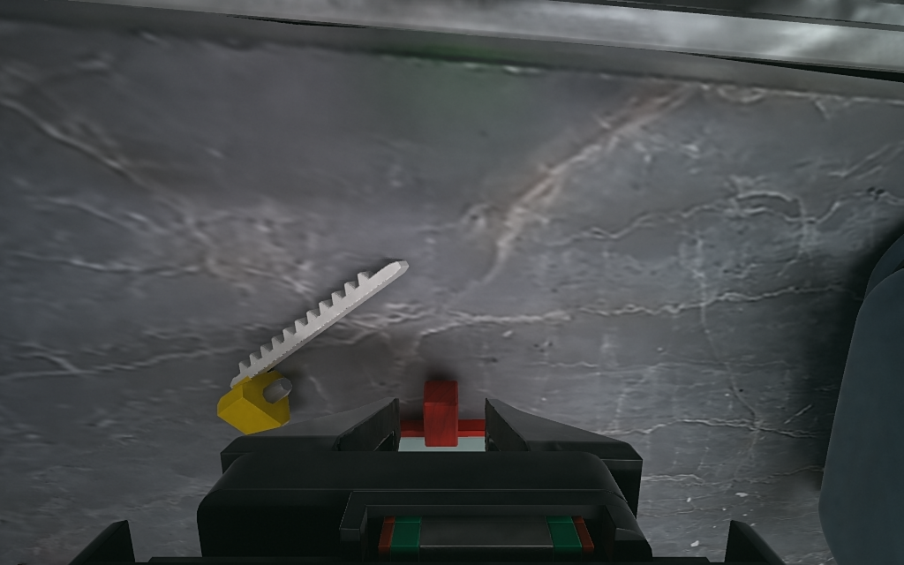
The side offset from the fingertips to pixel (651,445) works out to 9.8 cm to the right.
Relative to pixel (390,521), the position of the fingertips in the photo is higher.
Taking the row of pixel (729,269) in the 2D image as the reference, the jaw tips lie below it.
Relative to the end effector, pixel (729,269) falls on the right.
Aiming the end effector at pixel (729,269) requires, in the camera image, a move up.
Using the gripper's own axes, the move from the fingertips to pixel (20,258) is 14.8 cm to the left, 5.9 cm up and 0.5 cm forward.
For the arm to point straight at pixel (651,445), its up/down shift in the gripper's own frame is 3.6 cm down.
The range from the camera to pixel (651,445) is 20.1 cm.
